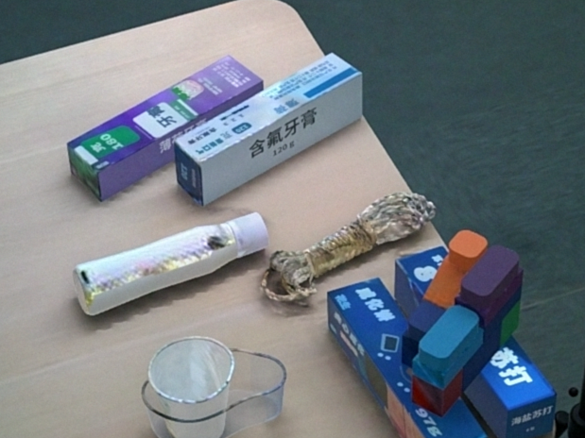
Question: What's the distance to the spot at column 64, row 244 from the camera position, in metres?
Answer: 1.84m

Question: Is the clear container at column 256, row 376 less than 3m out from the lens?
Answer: Yes

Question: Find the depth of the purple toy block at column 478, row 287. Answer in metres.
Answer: 1.59m

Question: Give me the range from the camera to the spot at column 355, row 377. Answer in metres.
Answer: 1.71m

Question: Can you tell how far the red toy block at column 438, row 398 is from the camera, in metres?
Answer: 1.59m

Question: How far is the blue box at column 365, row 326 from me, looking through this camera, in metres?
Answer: 1.68m

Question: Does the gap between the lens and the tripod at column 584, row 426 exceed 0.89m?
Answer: Yes

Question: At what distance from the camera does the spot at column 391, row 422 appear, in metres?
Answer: 1.67m

